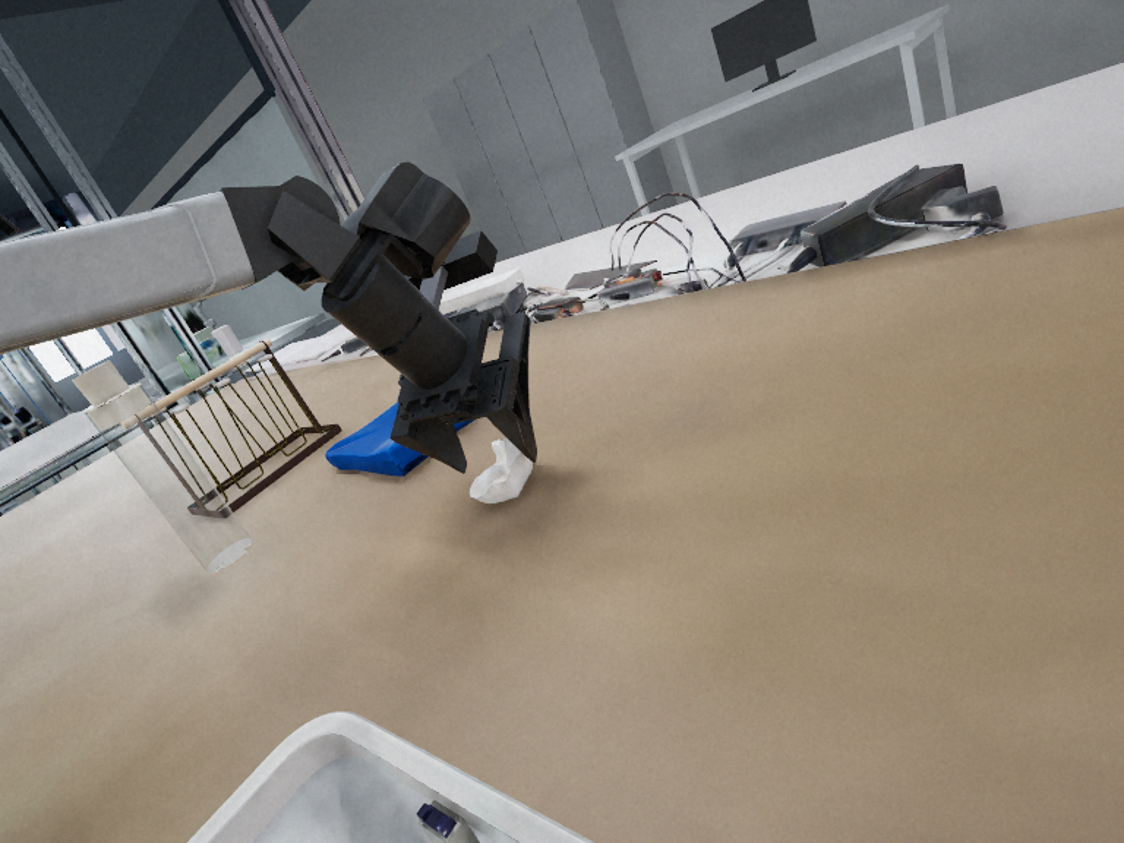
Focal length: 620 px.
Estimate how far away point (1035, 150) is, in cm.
81.5
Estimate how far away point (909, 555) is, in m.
0.32
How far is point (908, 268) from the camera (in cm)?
62.1
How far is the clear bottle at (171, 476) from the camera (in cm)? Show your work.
Real size ~ 21.4 cm
Opposite edges: (114, 400), (236, 563)
Size in the image = sqrt((236 - 114)**2 + (563 - 400)**2) = 204 px
Distance = focal length * real size / size in the image = 620 * 21.4 / 204 = 65.0 cm
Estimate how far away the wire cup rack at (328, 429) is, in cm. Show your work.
Real size ~ 18.7 cm
Opposite edges: (212, 370), (288, 471)
Size in the image = sqrt((288 - 212)**2 + (471 - 370)**2) = 126 px
Distance = focal length * real size / size in the image = 620 * 18.7 / 126 = 92.0 cm
